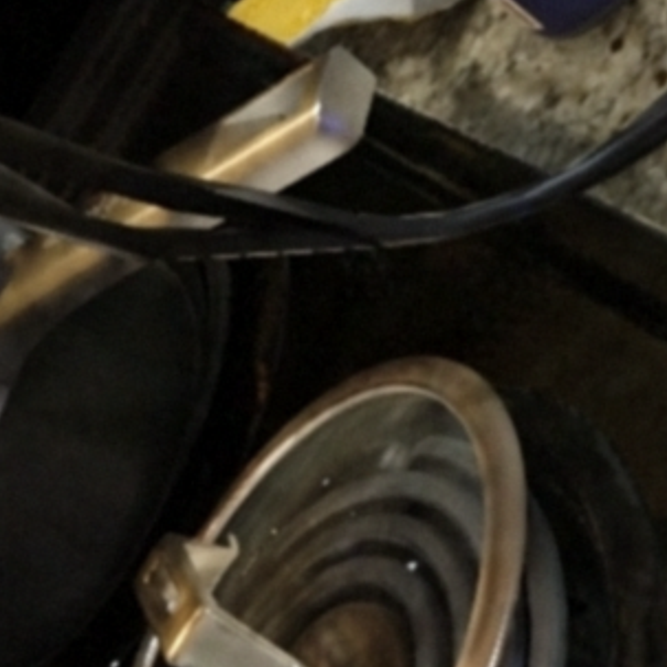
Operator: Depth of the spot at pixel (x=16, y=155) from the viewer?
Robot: 21.5 cm
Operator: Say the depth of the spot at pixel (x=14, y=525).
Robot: 46.1 cm
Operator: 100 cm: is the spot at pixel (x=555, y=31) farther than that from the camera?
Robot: no
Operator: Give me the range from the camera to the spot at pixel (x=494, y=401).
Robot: 36.9 cm
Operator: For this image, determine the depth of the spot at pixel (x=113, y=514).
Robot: 47.6 cm
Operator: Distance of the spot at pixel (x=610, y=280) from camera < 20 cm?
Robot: no
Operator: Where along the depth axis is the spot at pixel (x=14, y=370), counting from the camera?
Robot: 43.9 cm
